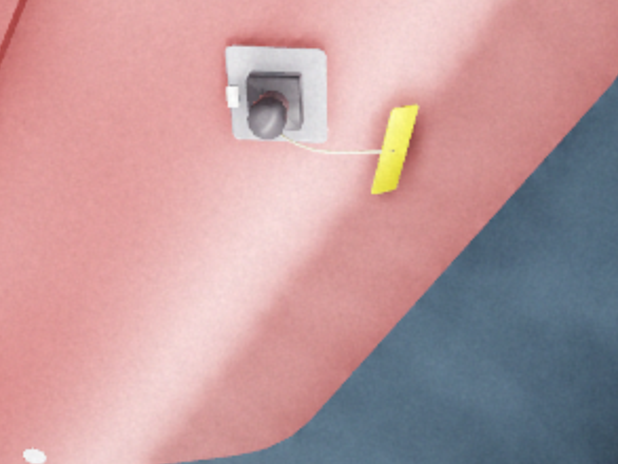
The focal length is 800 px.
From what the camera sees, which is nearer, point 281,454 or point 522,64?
point 522,64

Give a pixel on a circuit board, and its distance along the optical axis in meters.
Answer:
(273, 83), 0.303 meters

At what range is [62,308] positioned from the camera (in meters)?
0.396

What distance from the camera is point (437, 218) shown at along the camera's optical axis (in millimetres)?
347

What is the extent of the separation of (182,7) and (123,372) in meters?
0.195

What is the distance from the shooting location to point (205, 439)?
1.445 ft

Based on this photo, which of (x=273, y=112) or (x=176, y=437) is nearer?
(x=273, y=112)

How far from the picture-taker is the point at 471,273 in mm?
756

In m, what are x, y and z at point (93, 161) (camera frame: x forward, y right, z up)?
(0.348, -0.089, 0.029)

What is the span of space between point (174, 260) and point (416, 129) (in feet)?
0.420

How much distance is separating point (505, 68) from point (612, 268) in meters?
0.492

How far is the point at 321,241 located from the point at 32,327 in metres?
0.152

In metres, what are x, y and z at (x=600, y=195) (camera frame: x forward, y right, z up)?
(0.695, 0.261, 0.034)

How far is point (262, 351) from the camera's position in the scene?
1.313 ft

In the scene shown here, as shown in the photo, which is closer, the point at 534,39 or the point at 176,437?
the point at 534,39

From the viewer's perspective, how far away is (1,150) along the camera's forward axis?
1.147 feet

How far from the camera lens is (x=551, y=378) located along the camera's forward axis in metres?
0.823

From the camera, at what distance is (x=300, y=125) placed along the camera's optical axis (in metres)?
0.310
